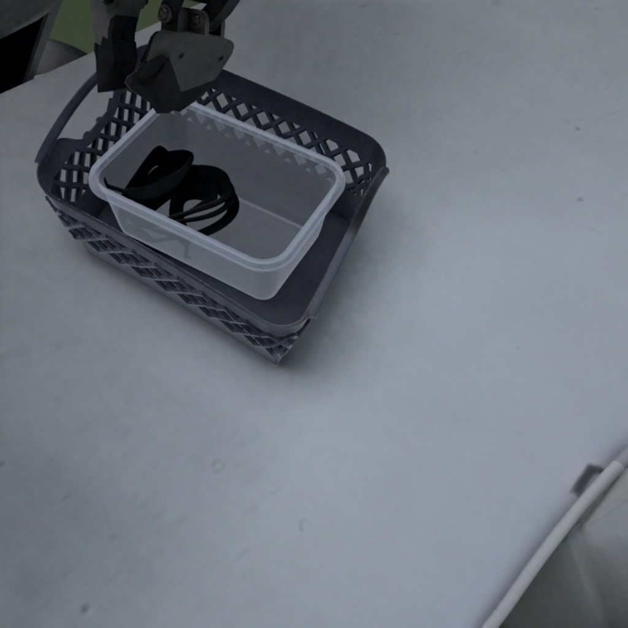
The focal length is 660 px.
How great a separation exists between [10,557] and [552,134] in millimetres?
487

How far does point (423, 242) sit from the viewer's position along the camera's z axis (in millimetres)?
467

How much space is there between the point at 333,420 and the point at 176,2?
238 millimetres

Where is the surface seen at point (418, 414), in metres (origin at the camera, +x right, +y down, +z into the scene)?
(0.062, 0.060, 0.394)

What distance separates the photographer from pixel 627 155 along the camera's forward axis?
0.533 meters

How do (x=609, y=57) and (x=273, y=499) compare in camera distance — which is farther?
(x=609, y=57)

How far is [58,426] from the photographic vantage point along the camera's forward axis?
37.2 centimetres

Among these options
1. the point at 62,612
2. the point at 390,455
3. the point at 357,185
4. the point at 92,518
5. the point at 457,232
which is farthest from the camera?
the point at 457,232

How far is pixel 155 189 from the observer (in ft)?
1.406

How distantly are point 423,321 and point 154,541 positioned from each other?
21.0 cm

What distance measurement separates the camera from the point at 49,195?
1.232ft

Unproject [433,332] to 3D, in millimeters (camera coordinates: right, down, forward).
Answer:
(77, 12, 426)

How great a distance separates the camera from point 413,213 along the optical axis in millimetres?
481

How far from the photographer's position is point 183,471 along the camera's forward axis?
36.4 cm

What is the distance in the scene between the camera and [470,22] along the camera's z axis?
2.024 ft

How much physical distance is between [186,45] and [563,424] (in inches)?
11.86
